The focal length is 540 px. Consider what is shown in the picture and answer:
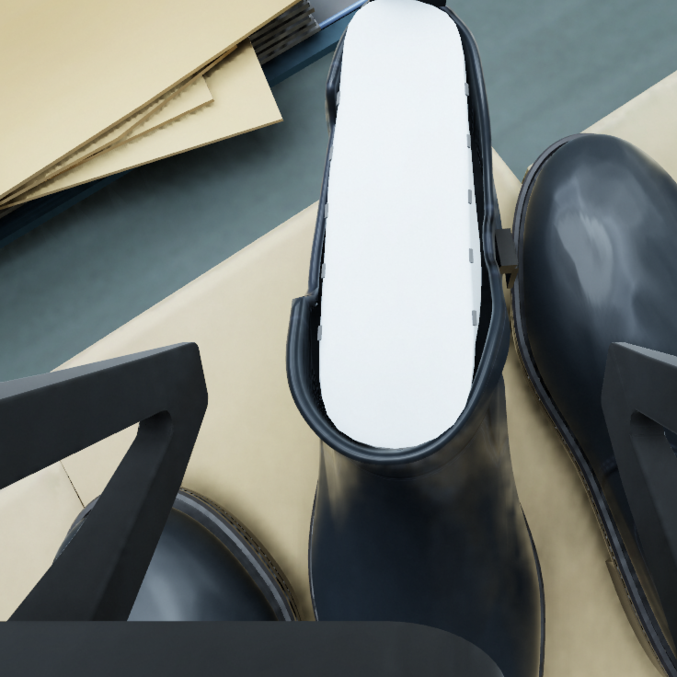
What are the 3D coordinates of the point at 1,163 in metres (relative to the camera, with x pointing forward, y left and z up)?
(0.356, 0.199, 0.110)

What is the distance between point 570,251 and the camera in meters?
0.201

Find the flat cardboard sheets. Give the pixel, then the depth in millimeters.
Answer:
[38, 58], 363 millimeters

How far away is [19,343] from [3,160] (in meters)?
0.138

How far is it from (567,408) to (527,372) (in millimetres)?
28

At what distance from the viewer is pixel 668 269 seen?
7.15 inches

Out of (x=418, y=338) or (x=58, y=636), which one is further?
(x=418, y=338)

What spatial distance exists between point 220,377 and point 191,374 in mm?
166

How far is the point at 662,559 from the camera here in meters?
0.078

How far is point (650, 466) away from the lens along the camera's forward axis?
83 mm

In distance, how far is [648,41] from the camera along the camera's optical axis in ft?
1.240

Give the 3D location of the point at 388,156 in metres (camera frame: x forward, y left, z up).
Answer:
(0.109, -0.011, 0.038)

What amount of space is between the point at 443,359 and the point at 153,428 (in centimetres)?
5.2

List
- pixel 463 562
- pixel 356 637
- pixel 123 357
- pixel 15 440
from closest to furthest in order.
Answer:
pixel 356 637, pixel 15 440, pixel 123 357, pixel 463 562

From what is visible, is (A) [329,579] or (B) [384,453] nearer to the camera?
(B) [384,453]

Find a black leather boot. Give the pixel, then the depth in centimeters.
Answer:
(407, 135), 10.9 centimeters

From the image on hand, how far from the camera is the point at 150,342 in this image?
0.280m

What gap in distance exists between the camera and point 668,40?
375 mm

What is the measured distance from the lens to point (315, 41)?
41.7 centimetres
